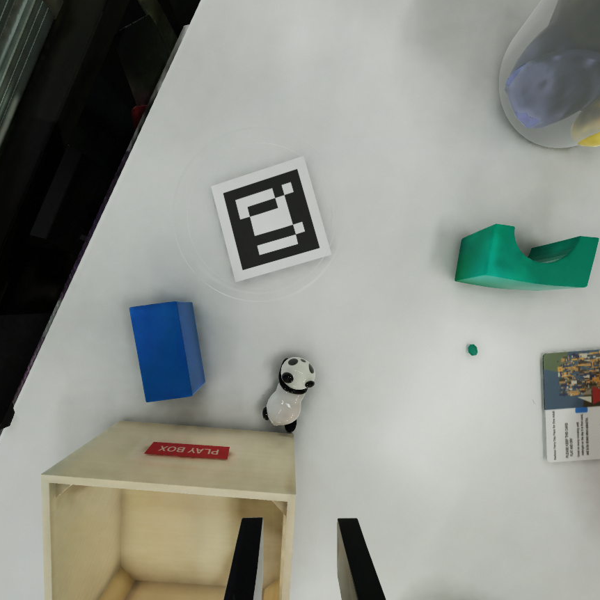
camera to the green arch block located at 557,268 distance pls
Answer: approximately 16.7 cm
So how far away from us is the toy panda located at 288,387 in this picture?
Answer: approximately 17.1 cm
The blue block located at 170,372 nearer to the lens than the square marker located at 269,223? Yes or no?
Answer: yes
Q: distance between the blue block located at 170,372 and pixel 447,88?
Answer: approximately 26.3 cm
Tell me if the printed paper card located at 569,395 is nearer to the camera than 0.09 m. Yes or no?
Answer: no
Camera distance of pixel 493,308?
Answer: approximately 19.6 cm
